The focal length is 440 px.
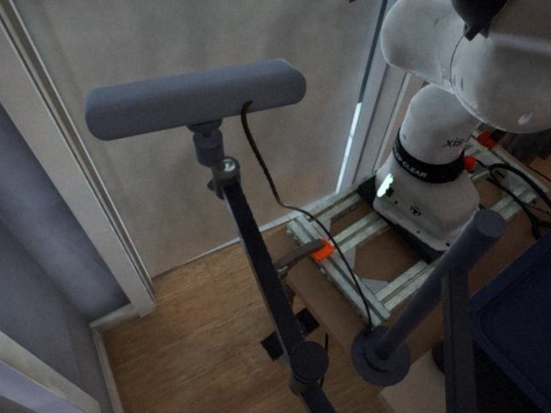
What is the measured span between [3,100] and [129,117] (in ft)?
1.637

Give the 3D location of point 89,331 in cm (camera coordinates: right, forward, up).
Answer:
(-58.0, 138.3, -39.1)

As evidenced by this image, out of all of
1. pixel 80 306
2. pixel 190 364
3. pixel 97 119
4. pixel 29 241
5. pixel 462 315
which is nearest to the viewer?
pixel 97 119

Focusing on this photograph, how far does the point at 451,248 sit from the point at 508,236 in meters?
0.547

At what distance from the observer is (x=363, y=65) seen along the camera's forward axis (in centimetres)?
128.5

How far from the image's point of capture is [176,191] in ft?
4.196

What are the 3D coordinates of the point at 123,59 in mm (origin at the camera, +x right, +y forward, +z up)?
(-301, 876, 291)

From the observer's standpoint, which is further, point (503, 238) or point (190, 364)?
point (190, 364)

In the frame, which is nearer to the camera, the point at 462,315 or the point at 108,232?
the point at 462,315

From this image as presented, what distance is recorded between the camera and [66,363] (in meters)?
0.980

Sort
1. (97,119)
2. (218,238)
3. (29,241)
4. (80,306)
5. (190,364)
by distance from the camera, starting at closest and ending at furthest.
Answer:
1. (97,119)
2. (29,241)
3. (80,306)
4. (190,364)
5. (218,238)

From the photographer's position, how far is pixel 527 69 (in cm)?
33.9

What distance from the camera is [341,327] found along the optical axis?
0.782m

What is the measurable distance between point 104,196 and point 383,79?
81.1 cm

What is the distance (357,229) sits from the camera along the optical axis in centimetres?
85.0

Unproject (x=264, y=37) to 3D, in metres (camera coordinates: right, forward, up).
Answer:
(-0.025, 1.017, 0.390)

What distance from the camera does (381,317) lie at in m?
0.764

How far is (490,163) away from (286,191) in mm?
784

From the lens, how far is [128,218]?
49.52 inches

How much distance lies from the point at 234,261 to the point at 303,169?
432 millimetres

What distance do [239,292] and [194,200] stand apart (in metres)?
0.414

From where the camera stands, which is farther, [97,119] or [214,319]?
[214,319]

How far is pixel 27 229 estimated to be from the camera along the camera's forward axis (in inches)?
38.86
